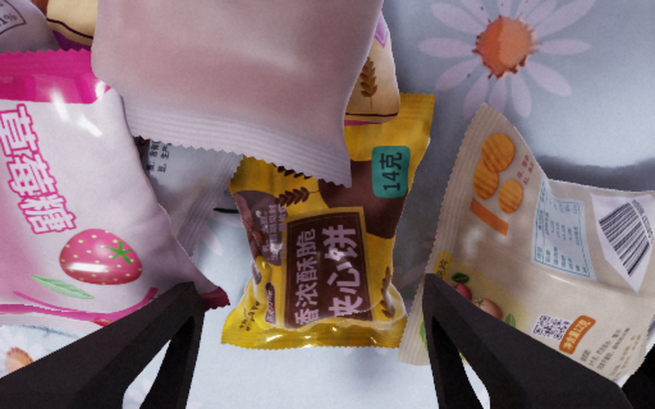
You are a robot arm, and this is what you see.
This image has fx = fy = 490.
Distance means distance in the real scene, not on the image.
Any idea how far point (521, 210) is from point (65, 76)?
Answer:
14.7 centimeters
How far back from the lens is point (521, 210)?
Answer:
16.9 centimeters
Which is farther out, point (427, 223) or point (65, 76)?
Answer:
point (427, 223)
